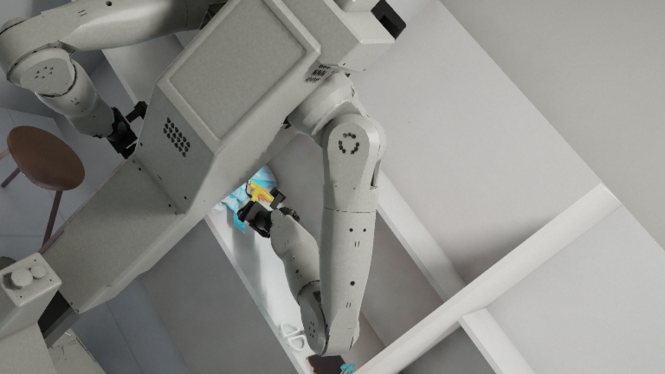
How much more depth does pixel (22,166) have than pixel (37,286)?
About 69 centimetres.
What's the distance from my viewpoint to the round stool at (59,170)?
About 214 centimetres.
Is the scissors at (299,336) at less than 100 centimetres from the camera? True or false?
False.
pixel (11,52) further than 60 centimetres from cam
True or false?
True.
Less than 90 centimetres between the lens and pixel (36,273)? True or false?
False.
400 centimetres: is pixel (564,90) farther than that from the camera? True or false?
False.
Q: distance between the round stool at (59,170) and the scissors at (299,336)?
About 99 centimetres.
